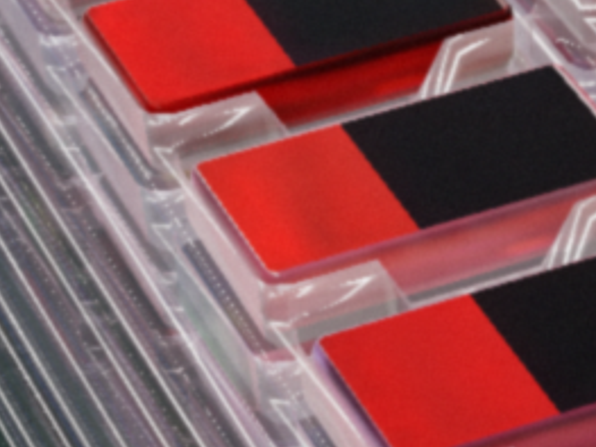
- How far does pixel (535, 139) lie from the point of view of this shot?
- 44.9 inches
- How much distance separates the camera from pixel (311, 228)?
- 43.8 inches
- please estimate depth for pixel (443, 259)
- 43.9 inches
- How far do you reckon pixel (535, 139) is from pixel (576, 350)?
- 3.7 inches
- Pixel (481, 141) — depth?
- 44.9 inches
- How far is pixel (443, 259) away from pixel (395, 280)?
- 0.6 inches
